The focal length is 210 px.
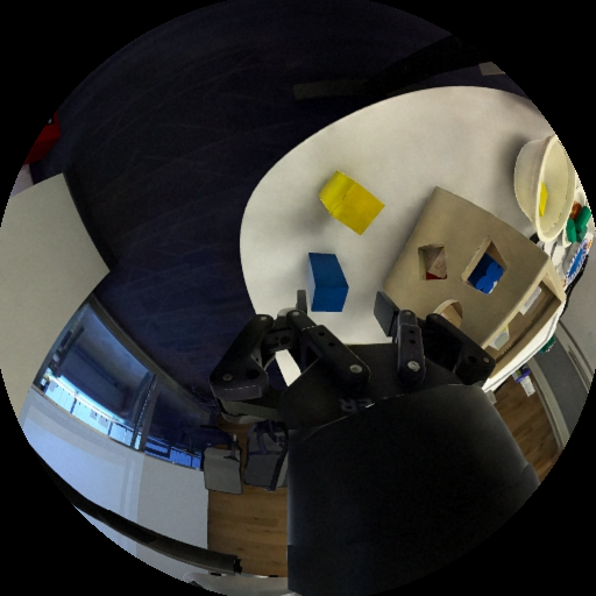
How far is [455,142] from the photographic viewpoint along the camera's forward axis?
0.429ft

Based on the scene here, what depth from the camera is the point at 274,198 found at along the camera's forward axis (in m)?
0.178

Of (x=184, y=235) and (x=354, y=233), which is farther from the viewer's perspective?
(x=184, y=235)

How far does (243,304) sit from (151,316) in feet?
2.460

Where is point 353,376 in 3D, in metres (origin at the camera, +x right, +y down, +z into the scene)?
(0.020, 0.028, 0.070)

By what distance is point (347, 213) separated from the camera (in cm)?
13.0

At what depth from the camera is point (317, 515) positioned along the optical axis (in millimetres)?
27

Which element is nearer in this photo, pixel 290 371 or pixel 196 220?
pixel 290 371

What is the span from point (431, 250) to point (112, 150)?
1.315 meters

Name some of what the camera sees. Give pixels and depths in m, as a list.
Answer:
- yellow block [352,206]: 0.127 m
- blue block [326,299]: 0.182 m

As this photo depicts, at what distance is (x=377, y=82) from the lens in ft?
1.257

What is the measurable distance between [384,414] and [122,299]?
172.9 cm

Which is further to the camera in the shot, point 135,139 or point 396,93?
point 135,139

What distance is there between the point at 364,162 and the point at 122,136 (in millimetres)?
1167

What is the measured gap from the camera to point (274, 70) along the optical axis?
475 millimetres

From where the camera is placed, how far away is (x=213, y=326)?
1375 mm

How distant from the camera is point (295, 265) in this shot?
0.227 metres

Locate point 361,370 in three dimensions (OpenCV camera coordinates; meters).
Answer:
(0.023, 0.027, 0.073)
